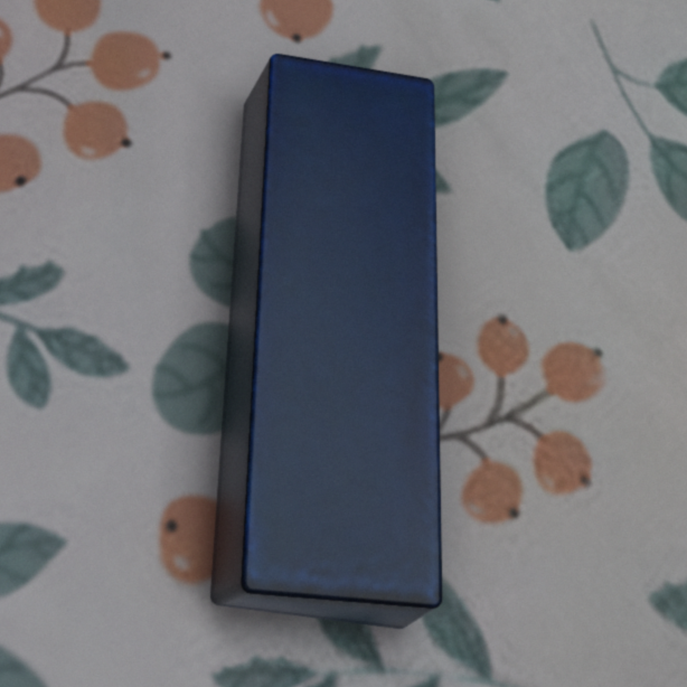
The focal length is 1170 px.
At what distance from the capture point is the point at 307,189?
326 millimetres

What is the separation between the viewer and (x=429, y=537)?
0.302 m

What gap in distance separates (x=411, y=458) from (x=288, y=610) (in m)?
0.052

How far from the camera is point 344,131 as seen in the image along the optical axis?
0.335 metres

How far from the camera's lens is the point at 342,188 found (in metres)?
0.329

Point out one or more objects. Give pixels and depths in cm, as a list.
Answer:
- blue box (359, 451): 30.6 cm

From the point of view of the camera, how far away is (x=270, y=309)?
31.2 cm

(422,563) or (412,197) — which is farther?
(412,197)

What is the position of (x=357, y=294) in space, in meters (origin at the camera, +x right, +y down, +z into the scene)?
(0.004, -0.013, 0.320)

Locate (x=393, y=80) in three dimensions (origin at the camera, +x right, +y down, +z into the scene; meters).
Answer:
(0.015, -0.078, 0.345)

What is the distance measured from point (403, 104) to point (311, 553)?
134 mm

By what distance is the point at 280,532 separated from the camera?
29.4 cm

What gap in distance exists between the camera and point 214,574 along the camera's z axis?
1.043 feet

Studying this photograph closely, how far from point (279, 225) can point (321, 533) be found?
0.085 metres

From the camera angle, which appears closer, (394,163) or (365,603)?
(365,603)

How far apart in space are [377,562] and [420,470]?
0.027m

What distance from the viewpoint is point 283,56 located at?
0.339 m
